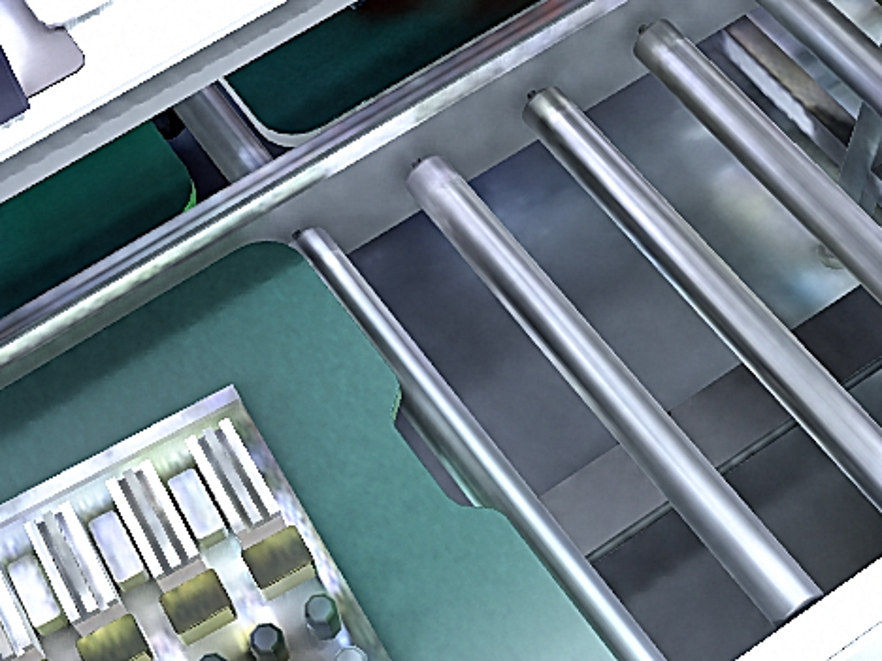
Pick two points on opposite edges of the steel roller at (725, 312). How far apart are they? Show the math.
Real span: about 3.9 cm
Opposite edges: (711, 327), (750, 290)
Span in the image = sqrt((750 - 711)^2 + (327 - 290)^2) = 54 px
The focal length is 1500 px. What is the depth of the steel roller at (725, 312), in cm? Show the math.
Distance from the camera = focal length * real span / span in the image = 1500 * 3.9 / 54 = 108.3 cm
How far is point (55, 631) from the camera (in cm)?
97.5
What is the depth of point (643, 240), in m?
1.124
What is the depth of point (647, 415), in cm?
104.6
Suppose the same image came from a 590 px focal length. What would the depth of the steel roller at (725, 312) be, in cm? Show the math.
Distance from the camera = focal length * real span / span in the image = 590 * 3.9 / 54 = 42.6 cm
